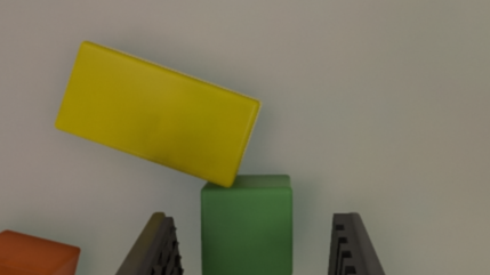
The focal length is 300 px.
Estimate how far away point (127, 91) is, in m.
0.09
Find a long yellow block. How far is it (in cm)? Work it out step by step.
Position in the image: (162, 119)
Edge pixels: (67, 82), (247, 144)
Span in the image = √((247 - 67)² + (144 - 82)²) = 190 px
True span ≈ 5.8 cm
Distance from the camera = focal length · true span / span in the image = 300 · 5.8 / 190 = 9.2 cm
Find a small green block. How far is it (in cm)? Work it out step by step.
Position in the image: (248, 235)
Edge pixels: (201, 226), (292, 226)
Span in the image = 292 - 201 = 91 px
True span ≈ 2.8 cm
Distance from the camera = focal length · true span / span in the image = 300 · 2.8 / 91 = 9.2 cm
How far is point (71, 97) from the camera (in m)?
0.09
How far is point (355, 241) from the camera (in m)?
0.07
